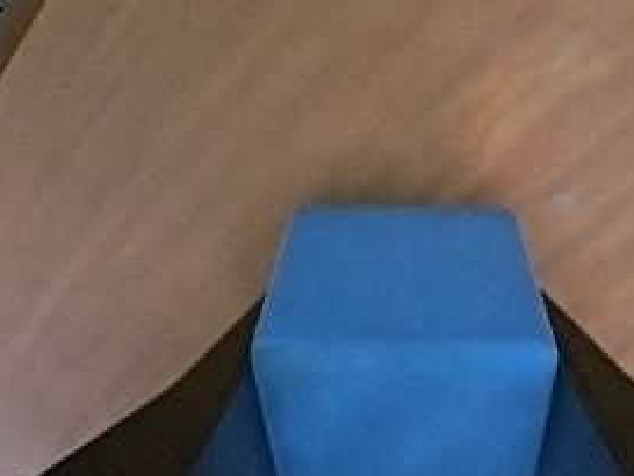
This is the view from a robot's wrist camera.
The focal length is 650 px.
**Taking depth into account, what's the distance between the blue block seen at x=361, y=354 and the surface at x=405, y=193?**
The direct distance between the blue block seen at x=361, y=354 and the surface at x=405, y=193 works out to 3.1cm.

**From the viewpoint of this shot, is the blue block seen at x=361, y=354 under 10cm away?**
yes

**What is the distance between the camera and the surface at x=577, y=251?**
The distance between the lens and the surface at x=577, y=251 is 8.7cm.

